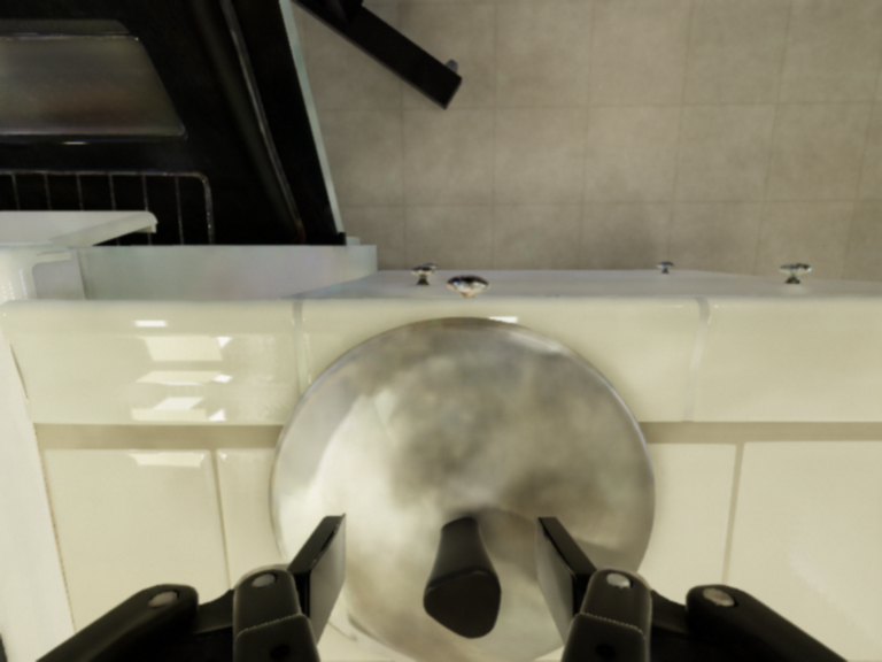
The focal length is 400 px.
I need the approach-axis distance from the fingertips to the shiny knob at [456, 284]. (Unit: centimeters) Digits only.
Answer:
13.1
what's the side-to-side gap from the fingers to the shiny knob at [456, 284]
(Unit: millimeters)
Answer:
right: 11
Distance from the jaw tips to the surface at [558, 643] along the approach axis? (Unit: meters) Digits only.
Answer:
0.039
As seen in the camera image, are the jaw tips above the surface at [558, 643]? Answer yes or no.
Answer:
yes
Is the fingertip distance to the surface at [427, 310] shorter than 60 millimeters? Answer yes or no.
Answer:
no
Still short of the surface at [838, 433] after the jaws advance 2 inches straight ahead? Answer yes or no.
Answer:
no
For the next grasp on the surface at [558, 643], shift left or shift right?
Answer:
right
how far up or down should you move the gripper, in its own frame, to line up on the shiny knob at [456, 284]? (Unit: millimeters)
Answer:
up: 112
